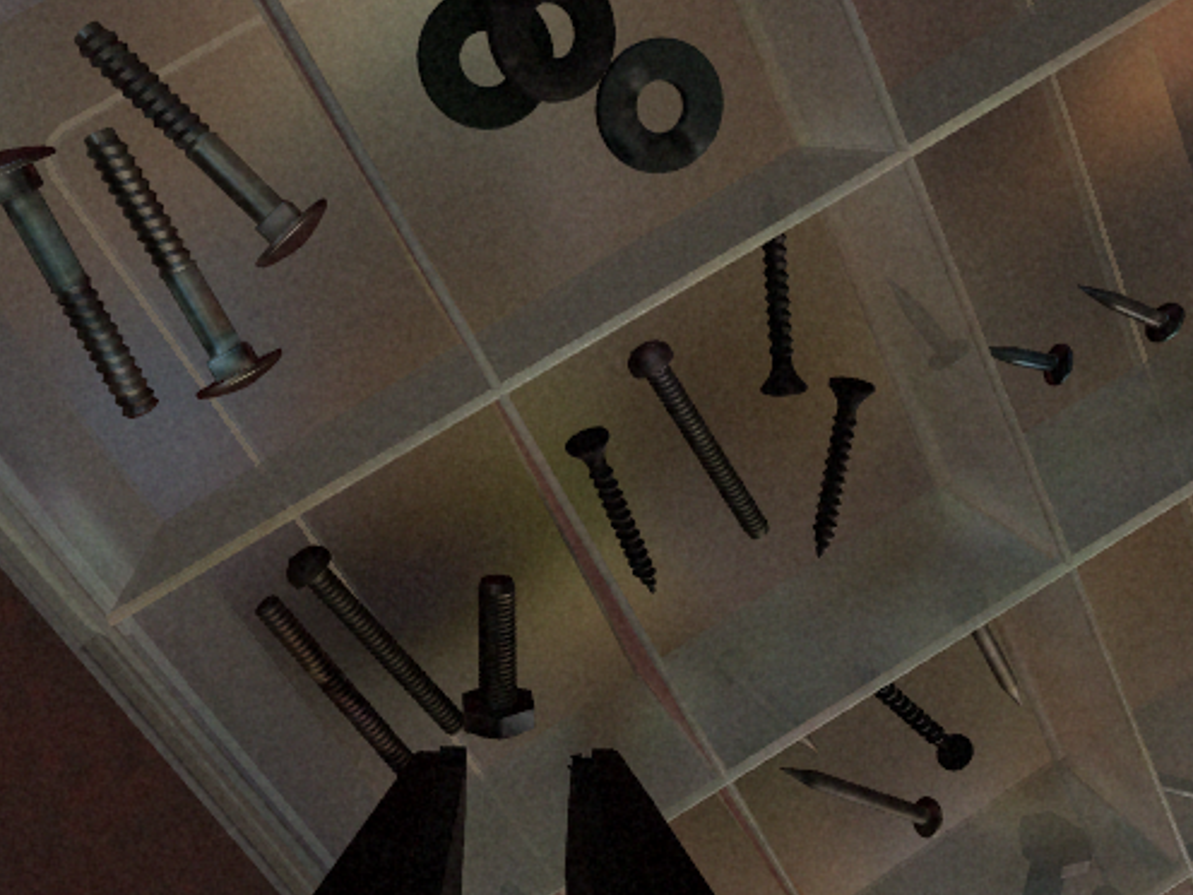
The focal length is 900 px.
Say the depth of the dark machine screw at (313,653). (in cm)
12 centimetres.
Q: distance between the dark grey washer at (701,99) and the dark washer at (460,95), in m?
0.03 metres.
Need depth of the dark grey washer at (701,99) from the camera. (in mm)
112 millimetres.
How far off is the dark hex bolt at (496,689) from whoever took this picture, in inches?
5 inches.
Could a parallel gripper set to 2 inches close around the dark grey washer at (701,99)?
Yep.
